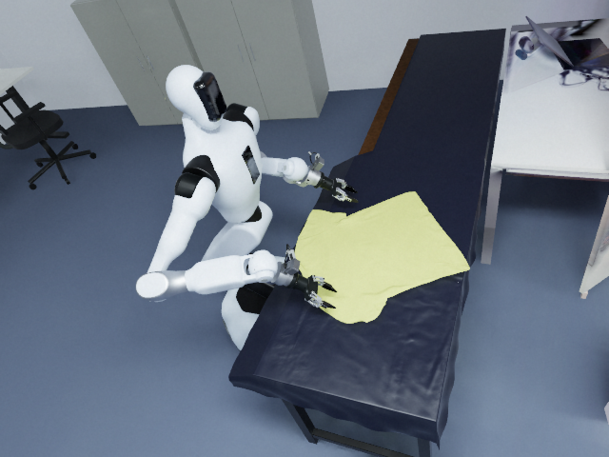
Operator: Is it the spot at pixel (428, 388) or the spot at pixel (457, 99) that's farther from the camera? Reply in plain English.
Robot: The spot at pixel (457, 99) is deeper.
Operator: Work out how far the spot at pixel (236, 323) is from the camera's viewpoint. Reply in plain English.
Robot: Estimated at 2.20 meters.
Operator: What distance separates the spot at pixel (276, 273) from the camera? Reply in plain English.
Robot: Looks like 1.45 meters.
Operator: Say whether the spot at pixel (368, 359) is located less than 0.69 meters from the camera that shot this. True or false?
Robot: false
